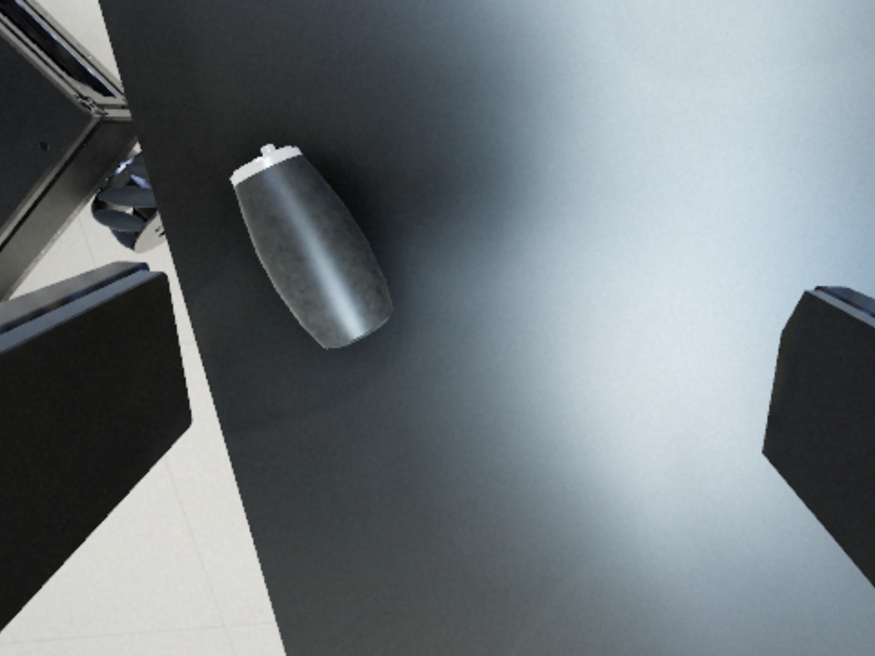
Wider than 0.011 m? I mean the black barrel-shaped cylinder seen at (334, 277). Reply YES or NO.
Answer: YES.
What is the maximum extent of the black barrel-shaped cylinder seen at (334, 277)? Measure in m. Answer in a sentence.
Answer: The maximum extent of the black barrel-shaped cylinder seen at (334, 277) is roughly 0.049 m.
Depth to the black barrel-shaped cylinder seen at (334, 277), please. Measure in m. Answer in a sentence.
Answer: The black barrel-shaped cylinder seen at (334, 277) appears at a camera distance of 0.134 m.
